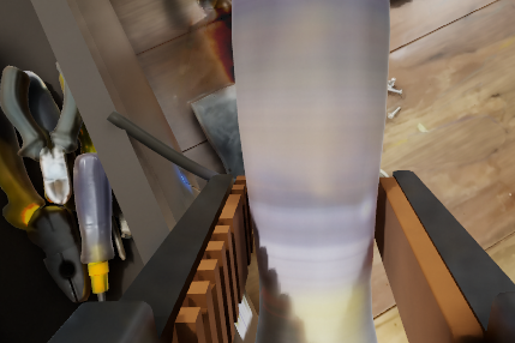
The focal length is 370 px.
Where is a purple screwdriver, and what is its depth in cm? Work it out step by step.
Location: (94, 185)
Edge pixels: (91, 152), (96, 293)
Size in the image = sqrt((96 - 91)^2 + (293 - 152)^2) = 141 px
Actual size: about 11.1 cm
Depth = focal length * actual size / size in the image = 370 * 11.1 / 141 = 29.1 cm
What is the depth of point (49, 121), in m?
0.311
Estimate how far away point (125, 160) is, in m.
0.143
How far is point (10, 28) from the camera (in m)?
0.348
